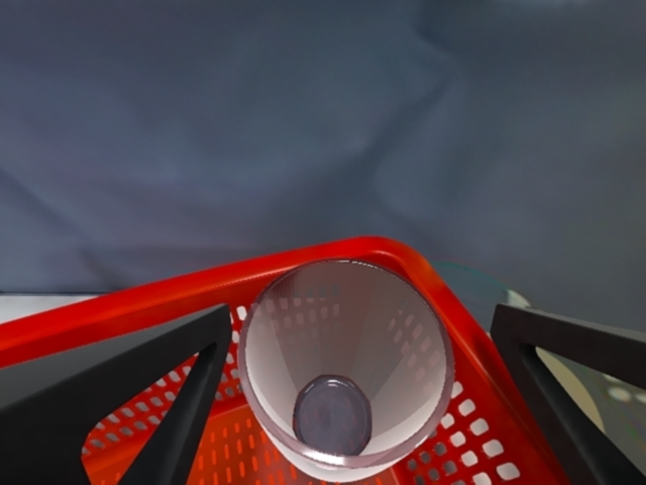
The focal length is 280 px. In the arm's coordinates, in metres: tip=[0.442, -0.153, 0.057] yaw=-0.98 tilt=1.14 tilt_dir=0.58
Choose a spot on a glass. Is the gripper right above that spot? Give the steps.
Glass: pixel (329, 335)
Where the gripper would land: (342, 406)
Gap right in the image: about -0.010 m
Gap up in the image: about 0.025 m
Image right, in the arm's axes = (cos(yaw), sin(yaw)) = (cos(-0.98), sin(-0.98)) = (0.557, -0.830)
Image up, in the arm's axes = (-sin(yaw), cos(yaw)) = (0.830, 0.557)
Move = gap right * image right + gap up * image up = -0.010 * (0.557, -0.830) + 0.025 * (0.830, 0.557) = (0.015, 0.022) m
Target = tip + move = (0.442, -0.153) + (0.015, 0.022) = (0.457, -0.131) m
Length of the move = sqrt(0.015^2 + 0.022^2) = 0.027 m
Lined up (within 0.02 m)? 0.027 >= 0.02, so no
